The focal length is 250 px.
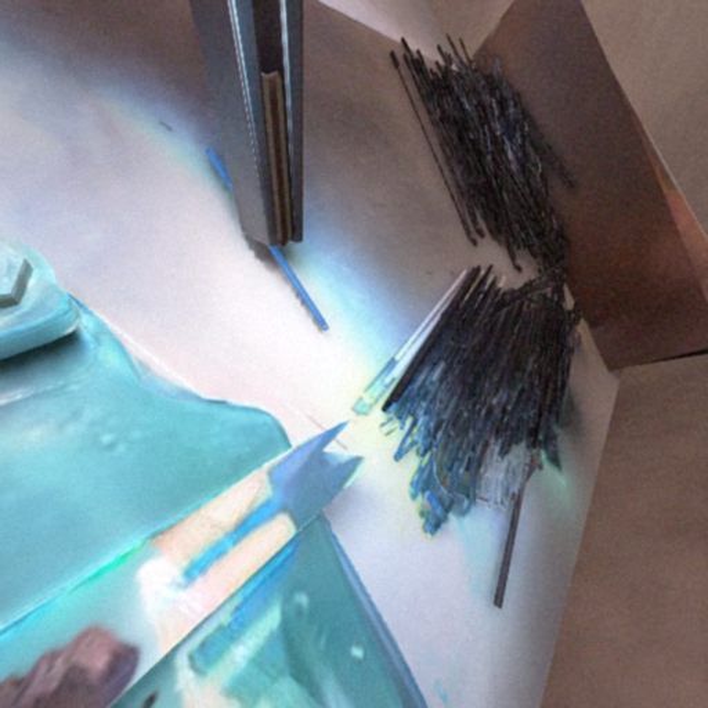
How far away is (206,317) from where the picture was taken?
0.337 feet

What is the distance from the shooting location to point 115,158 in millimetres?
100

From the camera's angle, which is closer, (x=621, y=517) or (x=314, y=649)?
(x=314, y=649)

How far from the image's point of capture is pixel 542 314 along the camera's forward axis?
0.877ft

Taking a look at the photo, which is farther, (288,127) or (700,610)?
(700,610)

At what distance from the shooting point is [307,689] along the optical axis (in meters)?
0.070

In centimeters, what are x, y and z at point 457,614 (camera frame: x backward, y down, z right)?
(-12.7, 13.1, 5.2)

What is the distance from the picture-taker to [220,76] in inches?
3.09

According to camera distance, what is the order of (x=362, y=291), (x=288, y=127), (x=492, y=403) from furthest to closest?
1. (x=492, y=403)
2. (x=362, y=291)
3. (x=288, y=127)

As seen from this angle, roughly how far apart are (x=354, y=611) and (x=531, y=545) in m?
0.155

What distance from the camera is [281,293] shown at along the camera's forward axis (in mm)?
123

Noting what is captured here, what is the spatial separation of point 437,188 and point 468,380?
0.587ft

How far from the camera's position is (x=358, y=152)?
0.184m

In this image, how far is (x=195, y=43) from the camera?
13.4 centimetres

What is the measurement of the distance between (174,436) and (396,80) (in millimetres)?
346

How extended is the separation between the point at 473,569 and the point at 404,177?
0.895 ft

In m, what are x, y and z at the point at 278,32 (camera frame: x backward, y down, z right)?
(-0.074, -0.094, -0.022)
